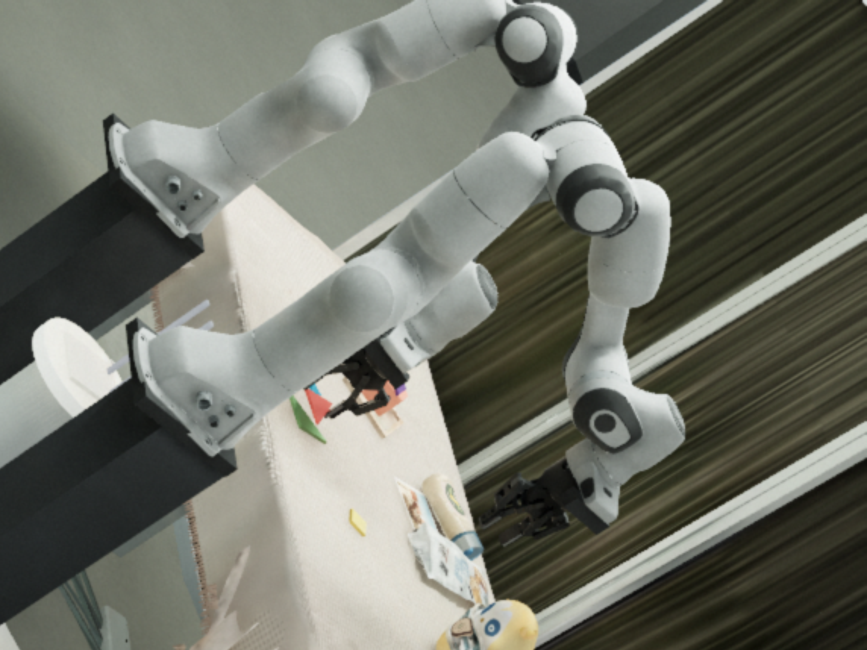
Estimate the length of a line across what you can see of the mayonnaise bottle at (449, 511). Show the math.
Actual span ≈ 11.4 cm
Endpoints: (431, 475), (460, 533)
Span in the image = √((460 − 431)² + (533 − 475)²) = 65 px
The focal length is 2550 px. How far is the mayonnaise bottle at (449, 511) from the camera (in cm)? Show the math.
Distance = focal length × actual span / span in the image = 2550 × 11.4 / 65 = 447.2 cm
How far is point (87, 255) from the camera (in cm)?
404.8
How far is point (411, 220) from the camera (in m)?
3.566
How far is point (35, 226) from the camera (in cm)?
416.4
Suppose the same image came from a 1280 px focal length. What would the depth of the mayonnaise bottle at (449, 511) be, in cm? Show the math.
Distance = focal length × actual span / span in the image = 1280 × 11.4 / 65 = 224.5 cm
